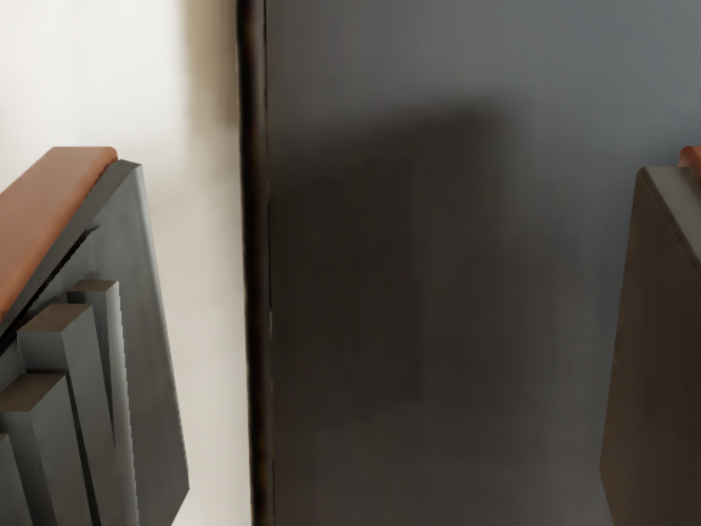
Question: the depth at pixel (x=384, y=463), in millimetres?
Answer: approximately 107 mm

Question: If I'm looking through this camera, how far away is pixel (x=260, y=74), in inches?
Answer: approximately 4 in

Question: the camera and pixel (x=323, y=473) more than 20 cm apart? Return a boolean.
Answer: false

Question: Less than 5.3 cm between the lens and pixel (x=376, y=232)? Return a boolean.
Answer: false

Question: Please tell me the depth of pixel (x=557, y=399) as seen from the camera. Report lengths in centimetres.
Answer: approximately 10 cm

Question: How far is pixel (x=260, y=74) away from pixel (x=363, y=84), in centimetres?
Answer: approximately 1 cm

